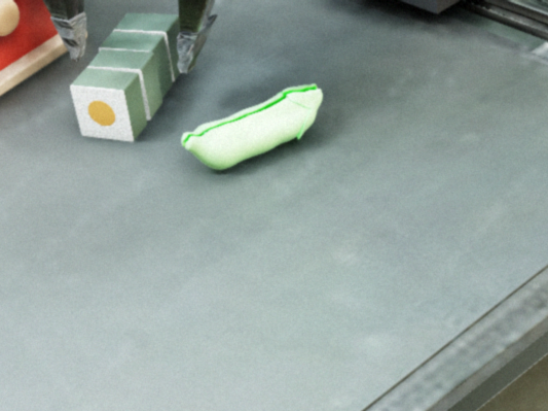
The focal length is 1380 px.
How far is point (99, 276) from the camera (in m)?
0.748
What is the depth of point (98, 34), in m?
0.975
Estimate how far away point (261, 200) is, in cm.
78.8
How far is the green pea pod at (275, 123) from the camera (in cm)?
84.4
